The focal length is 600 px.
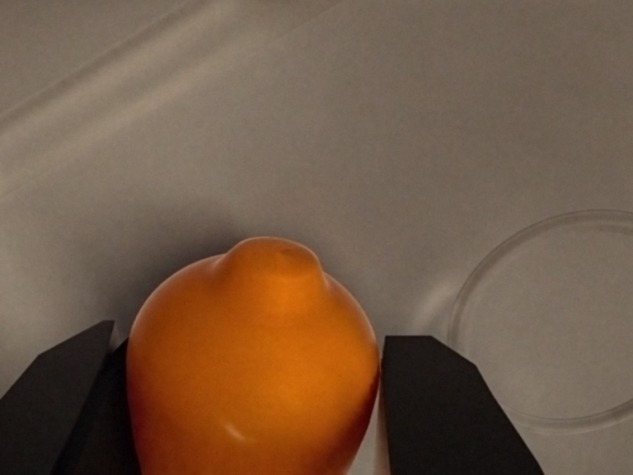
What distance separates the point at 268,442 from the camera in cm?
6.3

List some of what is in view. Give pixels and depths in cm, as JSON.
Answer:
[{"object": "orange vegetable", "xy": [302, 397], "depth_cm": 6.3}]

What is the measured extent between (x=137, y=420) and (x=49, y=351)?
0.56 inches

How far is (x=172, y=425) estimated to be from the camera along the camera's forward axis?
0.064 metres

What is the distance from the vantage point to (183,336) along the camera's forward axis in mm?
65

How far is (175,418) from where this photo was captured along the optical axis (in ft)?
0.208

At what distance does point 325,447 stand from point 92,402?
0.086 feet

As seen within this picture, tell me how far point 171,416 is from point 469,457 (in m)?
0.031

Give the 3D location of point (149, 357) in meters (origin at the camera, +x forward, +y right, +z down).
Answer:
(0.066, -0.018, 0.013)

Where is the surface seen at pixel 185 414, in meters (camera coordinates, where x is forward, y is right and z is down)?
(0.063, -0.014, 0.019)

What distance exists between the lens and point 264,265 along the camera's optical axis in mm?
67

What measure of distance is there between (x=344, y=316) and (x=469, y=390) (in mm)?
17

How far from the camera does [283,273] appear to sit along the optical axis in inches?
2.63

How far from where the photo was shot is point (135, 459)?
3.11 inches

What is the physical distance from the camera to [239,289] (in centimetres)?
6.6
